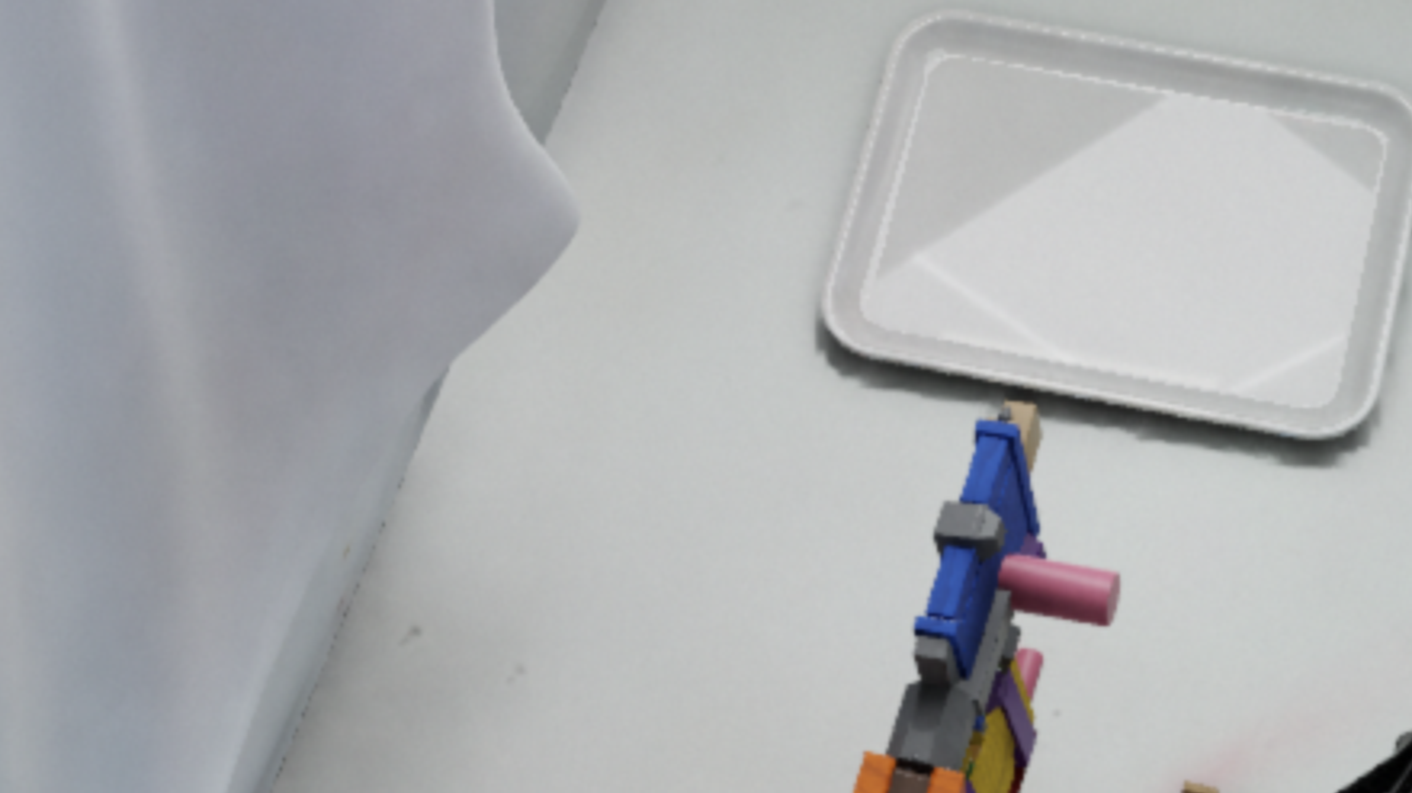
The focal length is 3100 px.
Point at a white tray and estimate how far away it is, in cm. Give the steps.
Pixel: (1214, 274)
Opposite edges: (856, 170), (1405, 272)
Size in pixels = √((1405 - 856)² + (272 - 170)²) = 558 px
Physical size ≈ 26.0 cm
Depth = focal length · physical size / size in pixels = 3100 · 26.0 / 558 = 144.4 cm
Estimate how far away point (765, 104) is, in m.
1.489
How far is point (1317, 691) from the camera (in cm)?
135.8
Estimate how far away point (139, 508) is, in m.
1.053
